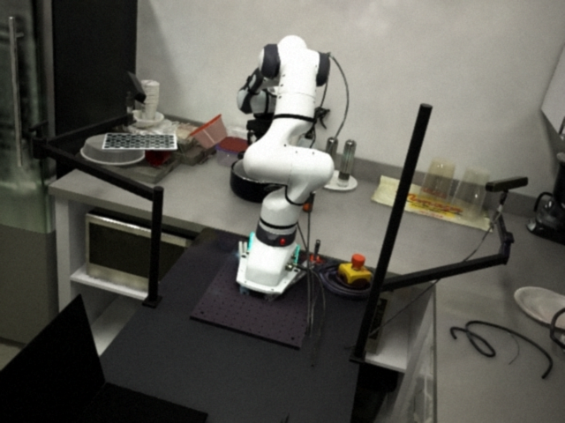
Camera-to-checkerboard calibration board @ (121, 141) range? Answer in feet.
approximately 7.8 ft

Give me the range from the camera to the stop button @ (351, 273). Answer in feet.
approximately 5.6 ft

Do you think the spot at pixel (184, 276) or the spot at pixel (361, 124) is closer to the camera?
the spot at pixel (184, 276)

Of the spot at pixel (337, 366) and the spot at pixel (317, 201), is the latter farther from the camera?
yep

Compute the depth of the spot at pixel (372, 127) in camera coordinates. Answer in feet.
approximately 8.4 ft

Depth reading at the spot at pixel (543, 66)? Answer in feet.
approximately 7.5 ft

How far is the checkerboard calibration board @ (121, 141) located from the stop button @ (351, 273)? Answer in feet.
approximately 4.0 ft

Along the viewing direction, how far away is the spot at pixel (198, 21)? Answer in feet.
approximately 8.3 ft

